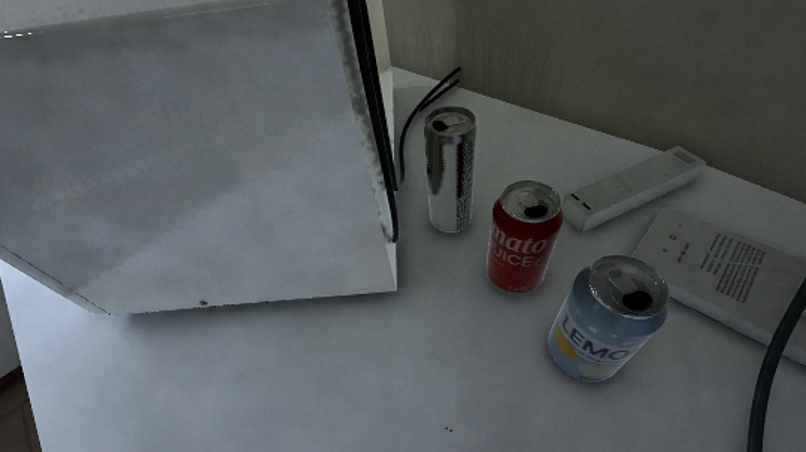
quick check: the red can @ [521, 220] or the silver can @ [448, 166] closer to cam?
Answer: red can
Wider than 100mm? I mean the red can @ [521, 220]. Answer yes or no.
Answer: no
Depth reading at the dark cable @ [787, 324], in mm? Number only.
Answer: 273
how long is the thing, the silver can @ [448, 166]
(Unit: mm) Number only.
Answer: 158
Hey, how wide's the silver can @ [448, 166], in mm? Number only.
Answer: 54
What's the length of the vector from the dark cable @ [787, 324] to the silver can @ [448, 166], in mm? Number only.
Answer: 311
